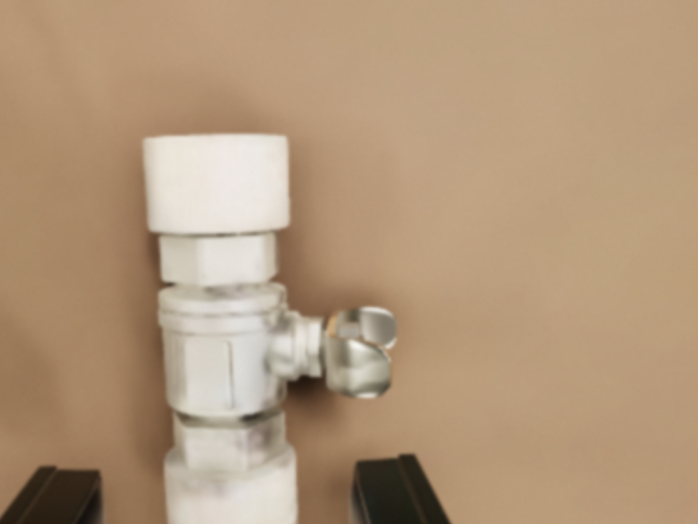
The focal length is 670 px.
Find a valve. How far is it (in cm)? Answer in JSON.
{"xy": [227, 191], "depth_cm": 14.5}
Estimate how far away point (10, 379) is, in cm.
18.5
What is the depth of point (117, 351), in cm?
18.5
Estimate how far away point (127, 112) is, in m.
0.173
